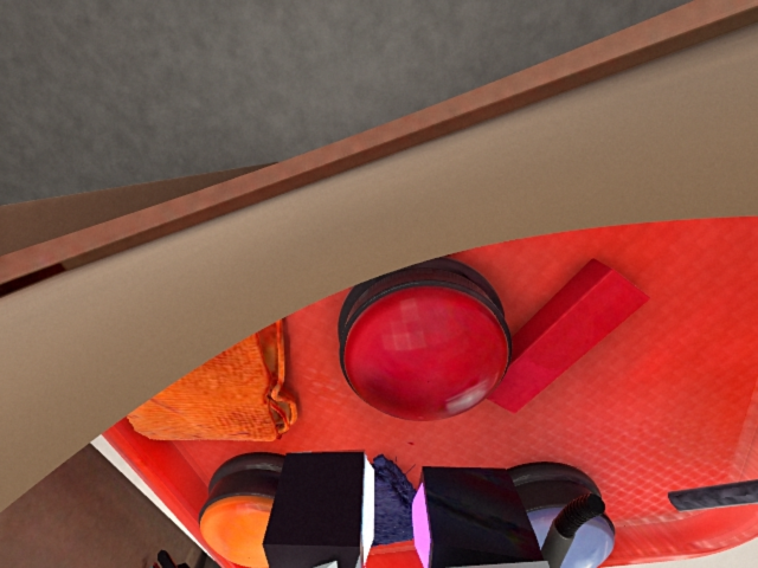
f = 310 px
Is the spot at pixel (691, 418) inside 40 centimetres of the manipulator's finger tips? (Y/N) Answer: Y
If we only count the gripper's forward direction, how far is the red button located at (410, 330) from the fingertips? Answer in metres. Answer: Around 0.029 metres to go.
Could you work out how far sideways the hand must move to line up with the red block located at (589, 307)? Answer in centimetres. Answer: Best guess: 8.7 centimetres to the right.
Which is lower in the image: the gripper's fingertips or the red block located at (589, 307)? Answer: The gripper's fingertips are lower in the image.
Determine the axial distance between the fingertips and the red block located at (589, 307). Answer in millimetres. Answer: About 47 millimetres.
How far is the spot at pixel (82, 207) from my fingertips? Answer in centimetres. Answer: Something like 34.9 centimetres.
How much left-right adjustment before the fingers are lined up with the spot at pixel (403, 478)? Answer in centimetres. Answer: About 1.1 centimetres to the right.
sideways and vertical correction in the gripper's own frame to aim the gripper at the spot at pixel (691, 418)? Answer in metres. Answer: It's 0.177 metres to the right and 0.042 metres down.
